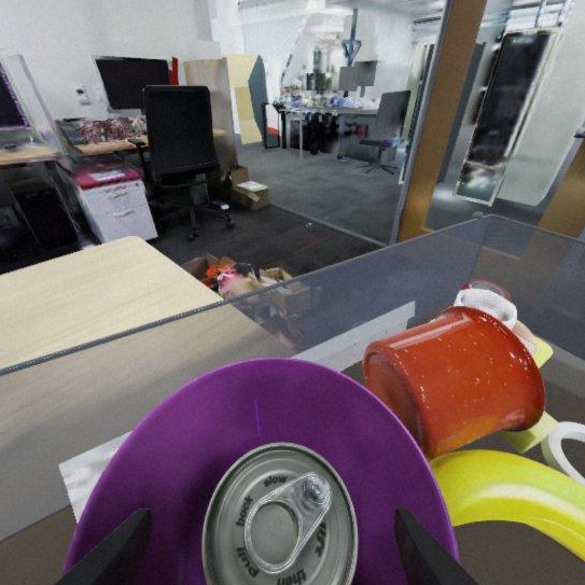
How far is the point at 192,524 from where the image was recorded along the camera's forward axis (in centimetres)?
17.0

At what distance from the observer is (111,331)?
1.029ft

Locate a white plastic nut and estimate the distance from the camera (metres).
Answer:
[502, 309], 0.306 metres

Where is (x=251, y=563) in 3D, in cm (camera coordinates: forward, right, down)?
(9.9, -1.4, 9.1)

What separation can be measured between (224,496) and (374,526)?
99 mm

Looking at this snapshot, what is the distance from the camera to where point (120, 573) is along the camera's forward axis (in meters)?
0.09

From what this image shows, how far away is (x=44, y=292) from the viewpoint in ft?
1.21

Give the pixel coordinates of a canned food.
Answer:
(254, 533)

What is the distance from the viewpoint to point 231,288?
825mm

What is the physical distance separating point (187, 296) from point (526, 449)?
0.35 meters

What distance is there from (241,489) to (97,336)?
0.27 metres

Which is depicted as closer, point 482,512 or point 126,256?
point 482,512

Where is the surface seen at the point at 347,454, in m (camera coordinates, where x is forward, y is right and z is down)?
(0.185, 0.035, 0.102)

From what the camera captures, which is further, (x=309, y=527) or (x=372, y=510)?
(x=372, y=510)

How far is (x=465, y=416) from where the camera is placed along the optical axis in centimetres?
16.8

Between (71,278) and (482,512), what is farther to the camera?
(71,278)

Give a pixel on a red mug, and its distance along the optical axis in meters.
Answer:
(493,390), 0.172 meters

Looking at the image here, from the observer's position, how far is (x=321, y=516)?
0.351ft

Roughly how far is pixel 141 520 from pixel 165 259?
0.39 metres

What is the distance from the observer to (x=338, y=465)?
0.19 m
